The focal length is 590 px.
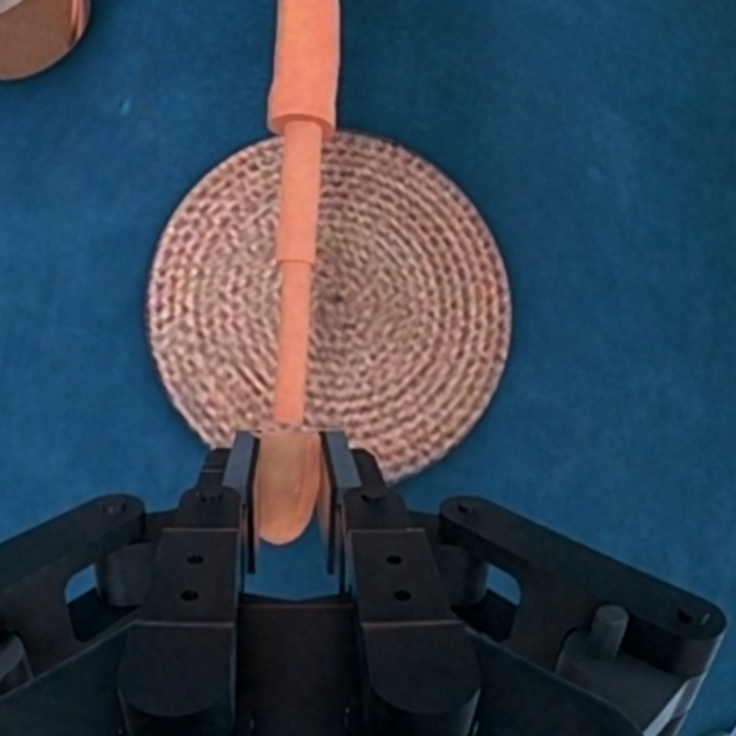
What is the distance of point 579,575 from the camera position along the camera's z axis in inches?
3.46

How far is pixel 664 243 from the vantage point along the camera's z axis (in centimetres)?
28.6

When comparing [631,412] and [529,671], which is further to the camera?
[631,412]

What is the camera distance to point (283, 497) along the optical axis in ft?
0.469

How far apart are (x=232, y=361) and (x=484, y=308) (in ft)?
0.370

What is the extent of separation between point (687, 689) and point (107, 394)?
0.236 metres

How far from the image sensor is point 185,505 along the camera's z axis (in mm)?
105

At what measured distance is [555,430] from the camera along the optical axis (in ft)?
0.876

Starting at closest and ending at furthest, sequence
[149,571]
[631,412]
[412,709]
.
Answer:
1. [412,709]
2. [149,571]
3. [631,412]

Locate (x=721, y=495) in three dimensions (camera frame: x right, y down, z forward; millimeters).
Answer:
(194, 71, 279)

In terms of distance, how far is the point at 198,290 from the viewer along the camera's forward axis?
0.798ft

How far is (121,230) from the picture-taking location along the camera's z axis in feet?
0.807

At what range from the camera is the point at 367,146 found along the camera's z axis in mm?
259

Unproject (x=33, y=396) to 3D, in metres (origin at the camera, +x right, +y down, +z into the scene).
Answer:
(-0.149, 0.014, 0.234)

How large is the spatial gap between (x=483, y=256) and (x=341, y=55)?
0.409 ft

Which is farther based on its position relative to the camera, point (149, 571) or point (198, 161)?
point (198, 161)

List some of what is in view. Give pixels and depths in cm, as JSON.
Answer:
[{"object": "brown container", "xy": [59, 9], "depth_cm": 21.5}]

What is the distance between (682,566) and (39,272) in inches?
13.90
